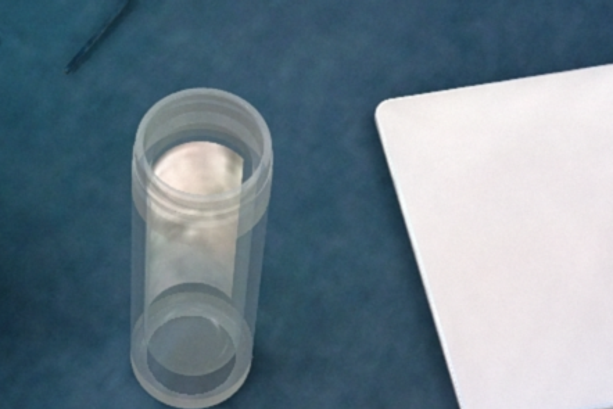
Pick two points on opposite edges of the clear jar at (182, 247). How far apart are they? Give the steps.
Real span: about 6.1 cm
Edges: (131, 247), (263, 248)
Apparent span = sqrt((263 - 131)^2 + (248 - 247)^2) = 132 px
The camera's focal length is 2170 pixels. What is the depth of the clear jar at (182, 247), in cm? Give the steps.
Depth = focal length * real span / apparent span = 2170 * 6.1 / 132 = 100.3 cm
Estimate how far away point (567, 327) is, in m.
1.122
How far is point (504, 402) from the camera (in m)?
1.099
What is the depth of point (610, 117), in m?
1.192
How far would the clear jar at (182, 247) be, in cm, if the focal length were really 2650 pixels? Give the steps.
Depth = focal length * real span / apparent span = 2650 * 6.1 / 132 = 122.5 cm
